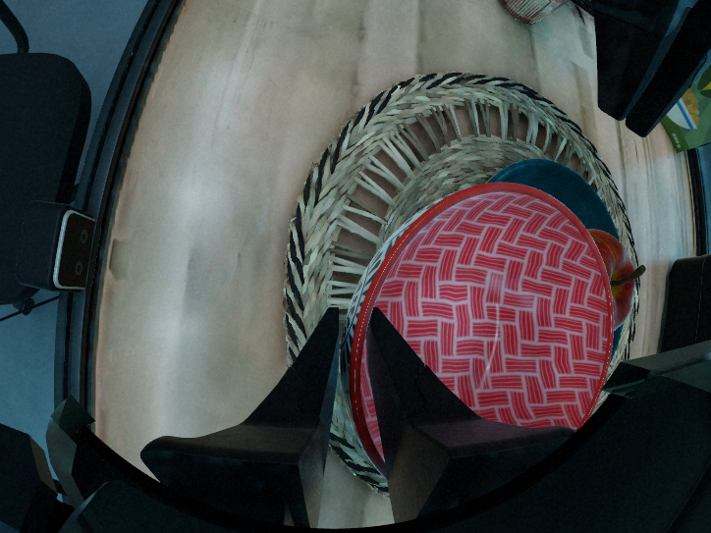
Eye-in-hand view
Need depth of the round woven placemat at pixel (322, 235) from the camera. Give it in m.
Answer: 0.23m
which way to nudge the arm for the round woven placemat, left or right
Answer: left
